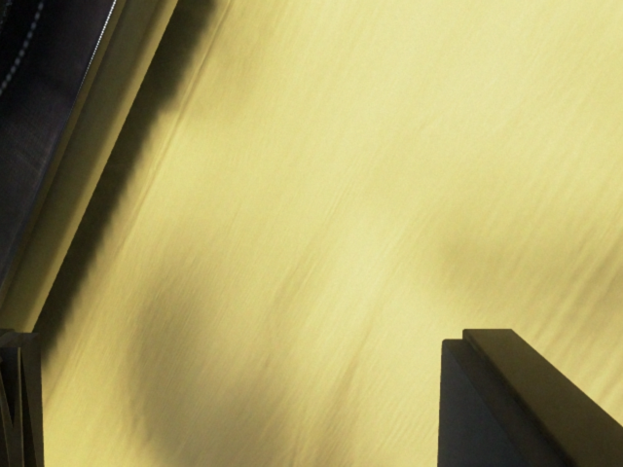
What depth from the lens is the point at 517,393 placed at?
0.069 meters

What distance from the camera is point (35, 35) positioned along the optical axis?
25.9cm

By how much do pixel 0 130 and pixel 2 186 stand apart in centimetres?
2.2

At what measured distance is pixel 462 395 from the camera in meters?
0.078

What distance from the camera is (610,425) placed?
6.2cm

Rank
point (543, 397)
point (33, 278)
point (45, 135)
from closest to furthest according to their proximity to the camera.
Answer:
point (543, 397) < point (45, 135) < point (33, 278)

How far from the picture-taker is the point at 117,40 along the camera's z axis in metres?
0.249

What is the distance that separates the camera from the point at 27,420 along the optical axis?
0.284ft

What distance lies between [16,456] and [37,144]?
19.9 cm

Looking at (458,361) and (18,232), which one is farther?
(18,232)

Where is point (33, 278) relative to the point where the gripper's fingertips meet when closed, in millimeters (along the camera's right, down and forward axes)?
(-106, -8, 192)

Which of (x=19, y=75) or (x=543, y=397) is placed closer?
(x=543, y=397)

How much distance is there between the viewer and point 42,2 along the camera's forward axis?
257 mm

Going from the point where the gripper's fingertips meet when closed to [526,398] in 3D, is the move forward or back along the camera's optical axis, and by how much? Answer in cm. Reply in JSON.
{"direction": "back", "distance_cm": 2.4}

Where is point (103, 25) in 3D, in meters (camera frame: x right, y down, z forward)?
(-0.074, -0.074, 0.241)

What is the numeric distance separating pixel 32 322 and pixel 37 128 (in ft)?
0.329

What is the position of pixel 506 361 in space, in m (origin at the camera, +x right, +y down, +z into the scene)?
(0.022, 0.014, 0.078)

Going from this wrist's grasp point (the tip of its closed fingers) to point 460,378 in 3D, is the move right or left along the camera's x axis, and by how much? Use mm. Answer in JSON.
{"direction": "right", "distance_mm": 27}

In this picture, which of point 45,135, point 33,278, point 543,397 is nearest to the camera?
point 543,397

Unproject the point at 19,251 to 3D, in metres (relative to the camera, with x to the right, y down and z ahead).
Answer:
(-0.115, 0.007, 0.268)

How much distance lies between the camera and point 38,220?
0.267 metres

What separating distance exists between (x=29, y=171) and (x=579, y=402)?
0.786 ft

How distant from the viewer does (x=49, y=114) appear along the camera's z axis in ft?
0.839

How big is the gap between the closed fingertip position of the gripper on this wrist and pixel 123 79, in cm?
20.0

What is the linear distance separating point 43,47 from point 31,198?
58mm
